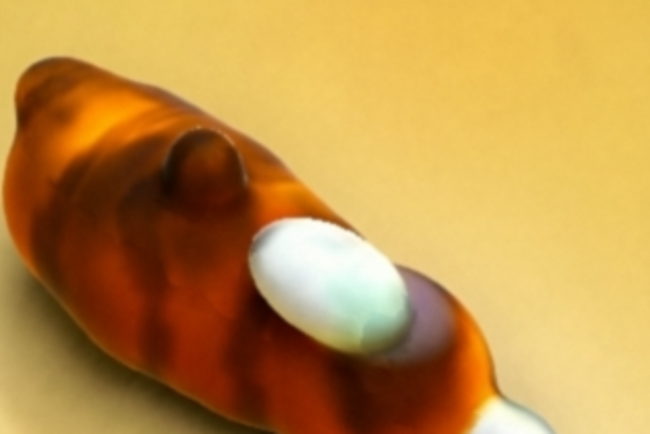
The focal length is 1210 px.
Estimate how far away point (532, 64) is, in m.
0.193
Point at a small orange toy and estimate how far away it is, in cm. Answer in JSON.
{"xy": [388, 406], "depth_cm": 12.4}
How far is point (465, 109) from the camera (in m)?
0.187
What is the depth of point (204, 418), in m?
0.152
